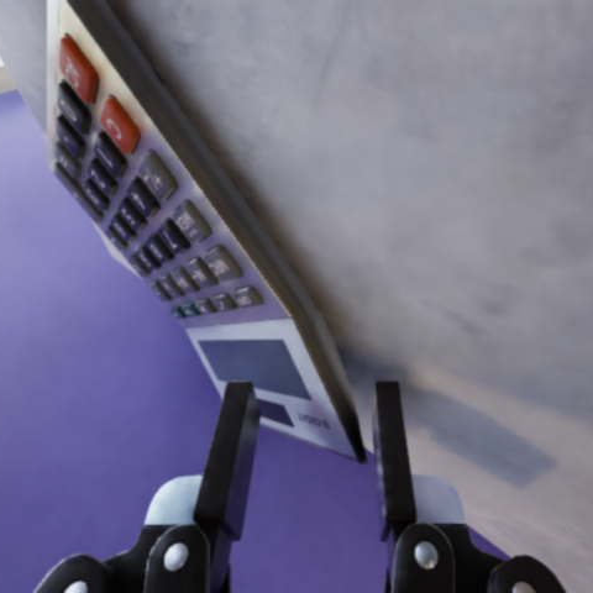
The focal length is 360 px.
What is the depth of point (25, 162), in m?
0.322
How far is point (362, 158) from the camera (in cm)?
6.9
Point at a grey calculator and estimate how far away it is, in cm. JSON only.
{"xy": [222, 243], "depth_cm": 9.5}
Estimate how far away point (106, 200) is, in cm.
12.6
